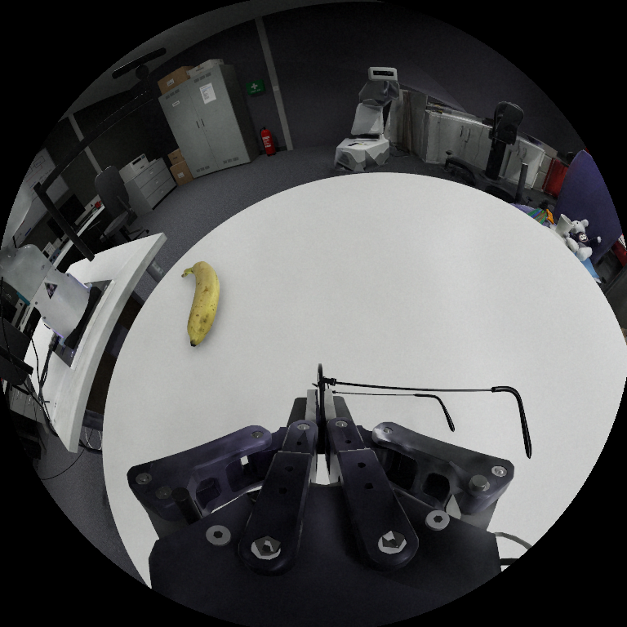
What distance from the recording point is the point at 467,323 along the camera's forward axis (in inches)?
10.04

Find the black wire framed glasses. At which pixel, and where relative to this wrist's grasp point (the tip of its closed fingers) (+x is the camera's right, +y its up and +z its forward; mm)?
(323,384), offset (1, 22, -29)

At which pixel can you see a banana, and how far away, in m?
(209, 282), 0.323 m

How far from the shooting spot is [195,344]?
0.286 metres

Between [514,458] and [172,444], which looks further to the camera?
[172,444]

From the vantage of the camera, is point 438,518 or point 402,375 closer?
point 438,518

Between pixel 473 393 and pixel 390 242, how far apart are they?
0.906 feet

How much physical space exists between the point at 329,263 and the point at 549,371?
403 mm

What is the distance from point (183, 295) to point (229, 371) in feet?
0.654

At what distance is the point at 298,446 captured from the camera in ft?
0.222

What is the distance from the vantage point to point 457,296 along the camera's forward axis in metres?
0.280

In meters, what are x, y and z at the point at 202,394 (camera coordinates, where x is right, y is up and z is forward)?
(-0.152, -0.111, 0.260)

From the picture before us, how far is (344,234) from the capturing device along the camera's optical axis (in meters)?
0.383

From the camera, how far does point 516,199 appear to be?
2.277ft

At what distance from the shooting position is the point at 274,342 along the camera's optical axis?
288mm

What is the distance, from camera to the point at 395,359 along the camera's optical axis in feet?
0.819

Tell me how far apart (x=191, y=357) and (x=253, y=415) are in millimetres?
137

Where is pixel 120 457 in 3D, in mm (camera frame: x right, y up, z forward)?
(-323, -241, 209)

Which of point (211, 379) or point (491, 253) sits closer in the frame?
point (211, 379)
